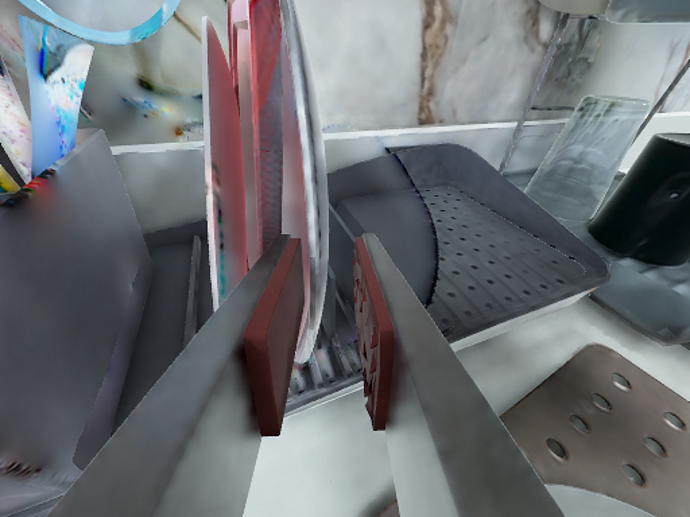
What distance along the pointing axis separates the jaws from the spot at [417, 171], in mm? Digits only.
278
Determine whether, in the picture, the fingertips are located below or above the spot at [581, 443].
above
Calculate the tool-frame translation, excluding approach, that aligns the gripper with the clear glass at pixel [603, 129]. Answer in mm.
right: 292, up: 54
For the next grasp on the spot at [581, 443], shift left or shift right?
right
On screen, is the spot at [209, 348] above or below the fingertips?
below
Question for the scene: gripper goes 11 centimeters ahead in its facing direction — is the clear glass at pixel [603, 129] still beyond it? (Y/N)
Y
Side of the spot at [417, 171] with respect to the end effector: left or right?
right
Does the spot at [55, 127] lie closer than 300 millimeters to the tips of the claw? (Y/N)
Y
